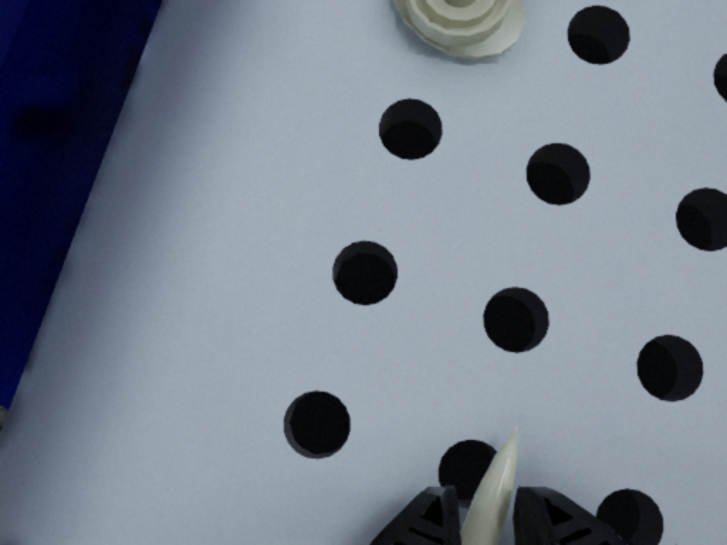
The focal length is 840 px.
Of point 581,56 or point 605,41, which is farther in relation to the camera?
point 581,56

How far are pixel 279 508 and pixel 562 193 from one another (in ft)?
0.32

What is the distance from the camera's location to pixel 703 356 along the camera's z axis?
0.423 feet

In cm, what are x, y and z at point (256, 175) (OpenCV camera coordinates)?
(-1.7, -1.5, 13.4)

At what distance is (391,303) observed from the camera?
13.0 cm

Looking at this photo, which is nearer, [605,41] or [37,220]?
[605,41]

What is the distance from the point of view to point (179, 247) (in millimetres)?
132

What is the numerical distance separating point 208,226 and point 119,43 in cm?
7.0

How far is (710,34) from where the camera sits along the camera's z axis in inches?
5.39

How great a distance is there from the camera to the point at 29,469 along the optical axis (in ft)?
0.42

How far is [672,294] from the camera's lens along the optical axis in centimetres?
13.1

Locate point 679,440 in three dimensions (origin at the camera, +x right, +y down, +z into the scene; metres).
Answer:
(0.048, 0.025, 0.127)

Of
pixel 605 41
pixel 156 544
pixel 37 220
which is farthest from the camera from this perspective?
pixel 37 220

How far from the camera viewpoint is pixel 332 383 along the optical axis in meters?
0.13

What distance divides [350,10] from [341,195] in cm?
3.1

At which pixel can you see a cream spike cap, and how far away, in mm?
(480,530), 115 mm

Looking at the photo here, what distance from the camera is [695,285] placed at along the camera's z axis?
131mm

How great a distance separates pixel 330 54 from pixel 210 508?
0.07 metres
